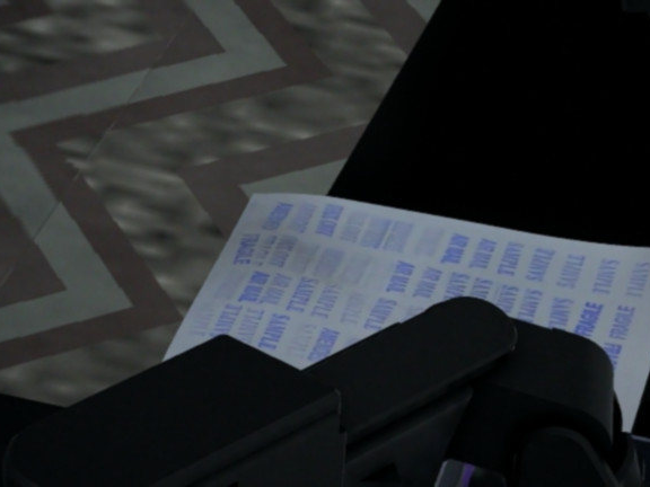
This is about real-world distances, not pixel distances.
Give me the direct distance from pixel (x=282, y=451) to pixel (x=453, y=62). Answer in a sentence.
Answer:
They're about 0.86m apart.
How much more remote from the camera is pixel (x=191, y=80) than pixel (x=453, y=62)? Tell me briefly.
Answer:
Around 0.78m deeper.
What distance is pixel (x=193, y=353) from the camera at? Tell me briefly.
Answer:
Approximately 1.44m.
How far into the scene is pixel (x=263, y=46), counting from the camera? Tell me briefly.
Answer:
Roughly 3.04m.
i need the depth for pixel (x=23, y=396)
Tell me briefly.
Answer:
Roughly 2.62m.
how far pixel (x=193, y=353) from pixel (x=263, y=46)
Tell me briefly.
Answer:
Looks like 1.62m.
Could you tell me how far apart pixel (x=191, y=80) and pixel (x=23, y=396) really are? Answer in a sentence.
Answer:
I'd say 0.49m.
